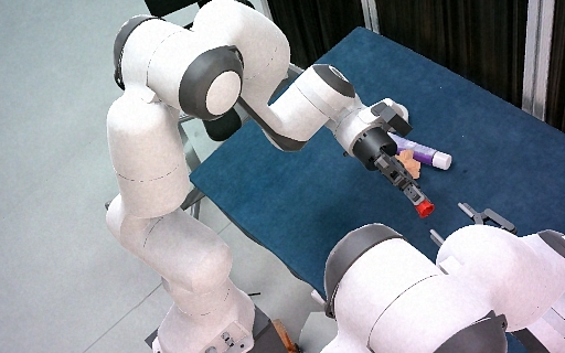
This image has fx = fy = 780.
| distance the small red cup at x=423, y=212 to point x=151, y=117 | 0.56 m |
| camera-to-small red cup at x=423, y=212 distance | 1.41 m |
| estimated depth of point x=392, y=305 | 0.78 m |
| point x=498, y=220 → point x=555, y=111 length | 0.78 m |
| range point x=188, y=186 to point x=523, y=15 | 0.97 m |
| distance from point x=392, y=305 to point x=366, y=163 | 0.70 m |
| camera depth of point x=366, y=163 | 1.46 m |
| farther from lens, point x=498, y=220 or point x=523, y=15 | point x=523, y=15 |
